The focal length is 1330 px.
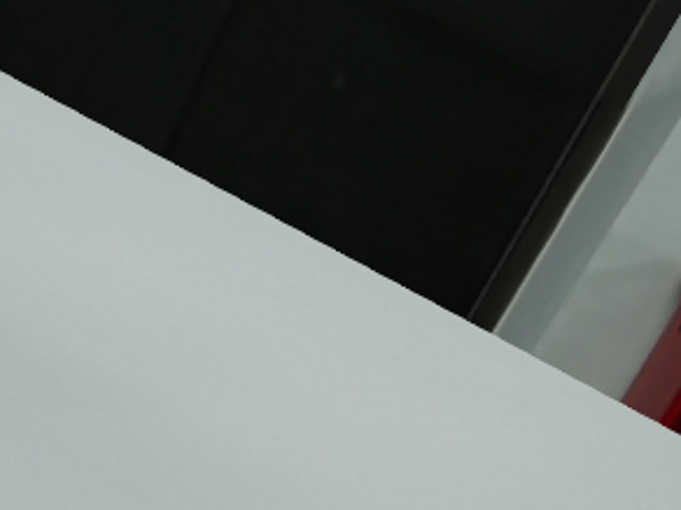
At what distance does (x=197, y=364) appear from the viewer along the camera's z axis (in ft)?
1.760

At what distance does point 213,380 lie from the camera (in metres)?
0.531

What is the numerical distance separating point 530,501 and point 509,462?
30 mm

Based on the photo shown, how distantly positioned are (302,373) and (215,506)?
0.437 ft

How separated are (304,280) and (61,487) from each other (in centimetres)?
27.4

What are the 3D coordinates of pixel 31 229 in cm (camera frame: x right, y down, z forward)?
(-13.3, -1.1, 57.4)

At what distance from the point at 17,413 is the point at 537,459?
10.55 inches

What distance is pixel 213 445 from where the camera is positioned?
485mm

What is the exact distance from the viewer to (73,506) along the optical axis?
1.350 feet

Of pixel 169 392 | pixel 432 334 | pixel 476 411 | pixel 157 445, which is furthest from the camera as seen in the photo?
pixel 432 334

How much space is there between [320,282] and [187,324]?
132mm

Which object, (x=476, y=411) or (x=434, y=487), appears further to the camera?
(x=476, y=411)

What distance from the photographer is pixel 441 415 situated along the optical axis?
23.97 inches

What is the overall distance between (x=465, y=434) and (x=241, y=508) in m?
0.172

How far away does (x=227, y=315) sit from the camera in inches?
23.33

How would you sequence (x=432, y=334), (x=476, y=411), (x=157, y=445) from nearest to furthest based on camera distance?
(x=157, y=445) → (x=476, y=411) → (x=432, y=334)

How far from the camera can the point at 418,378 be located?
634 millimetres

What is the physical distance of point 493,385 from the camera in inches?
26.50

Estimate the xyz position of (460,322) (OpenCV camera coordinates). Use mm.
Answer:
(66, 37, 733)

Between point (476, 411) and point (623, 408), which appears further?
point (623, 408)

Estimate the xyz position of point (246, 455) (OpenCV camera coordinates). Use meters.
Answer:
(-0.035, 0.074, 0.491)

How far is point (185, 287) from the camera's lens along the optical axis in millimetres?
597
